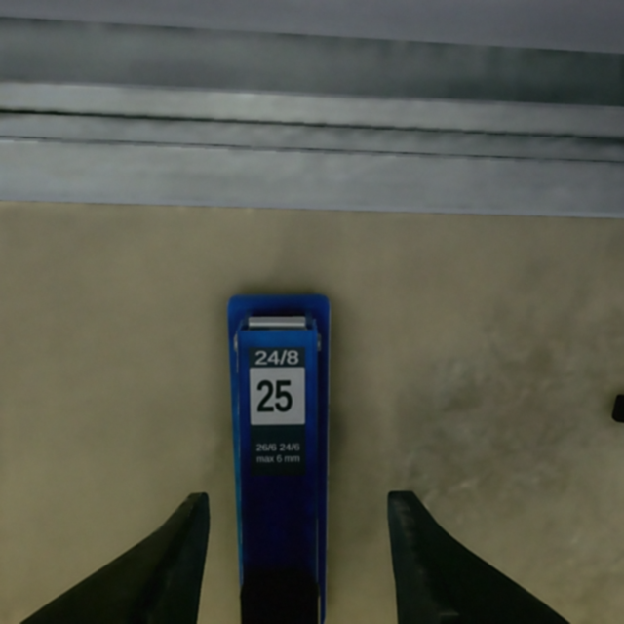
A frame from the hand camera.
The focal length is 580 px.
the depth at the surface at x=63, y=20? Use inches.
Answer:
8.7
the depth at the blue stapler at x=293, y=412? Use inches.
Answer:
6.9
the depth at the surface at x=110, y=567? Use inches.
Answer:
5.1
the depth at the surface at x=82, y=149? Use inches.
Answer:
8.0
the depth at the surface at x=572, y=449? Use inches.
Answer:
9.0
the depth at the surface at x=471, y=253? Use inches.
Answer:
8.0
